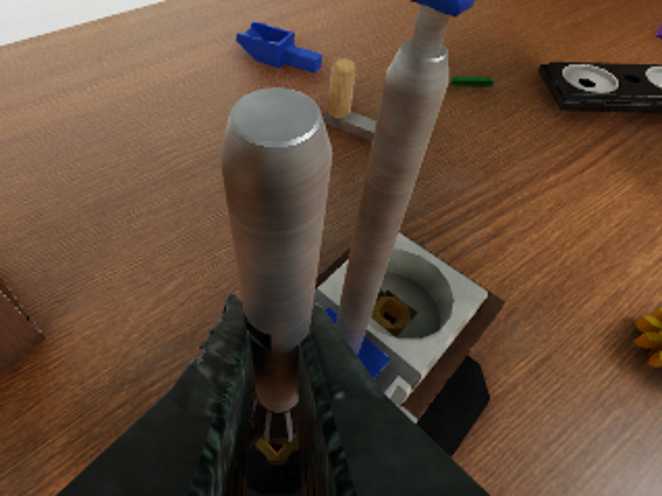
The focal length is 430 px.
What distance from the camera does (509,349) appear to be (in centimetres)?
24.1

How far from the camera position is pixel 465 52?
42.2cm

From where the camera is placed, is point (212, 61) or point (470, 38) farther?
point (470, 38)

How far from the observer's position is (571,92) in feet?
1.189

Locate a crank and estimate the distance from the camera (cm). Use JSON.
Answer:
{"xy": [335, 108], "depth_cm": 32.6}

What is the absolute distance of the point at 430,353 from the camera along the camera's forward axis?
0.161 meters

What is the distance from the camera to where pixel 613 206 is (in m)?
0.312

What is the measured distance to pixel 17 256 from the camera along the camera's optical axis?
0.798ft

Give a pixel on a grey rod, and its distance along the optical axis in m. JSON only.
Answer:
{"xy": [291, 162], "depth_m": 0.040}

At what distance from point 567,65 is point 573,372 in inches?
10.86

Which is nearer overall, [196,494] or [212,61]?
[196,494]

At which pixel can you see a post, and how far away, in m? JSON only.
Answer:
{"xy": [391, 189], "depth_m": 0.086}

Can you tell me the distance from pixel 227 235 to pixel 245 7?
31.7cm

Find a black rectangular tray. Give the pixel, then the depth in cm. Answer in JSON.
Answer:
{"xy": [613, 92], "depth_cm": 36.6}

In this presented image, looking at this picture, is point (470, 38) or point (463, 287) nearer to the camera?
point (463, 287)

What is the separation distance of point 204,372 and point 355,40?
16.71 inches

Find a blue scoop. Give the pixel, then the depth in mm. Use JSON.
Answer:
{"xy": [277, 52], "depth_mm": 373}

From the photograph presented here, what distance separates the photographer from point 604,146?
0.351 m

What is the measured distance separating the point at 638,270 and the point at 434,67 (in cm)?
27.2

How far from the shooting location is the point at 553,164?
0.333m

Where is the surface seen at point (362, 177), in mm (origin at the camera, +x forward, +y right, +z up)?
(309, 20, 51)

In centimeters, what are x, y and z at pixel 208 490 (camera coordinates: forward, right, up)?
(4.4, -1.3, -2.5)
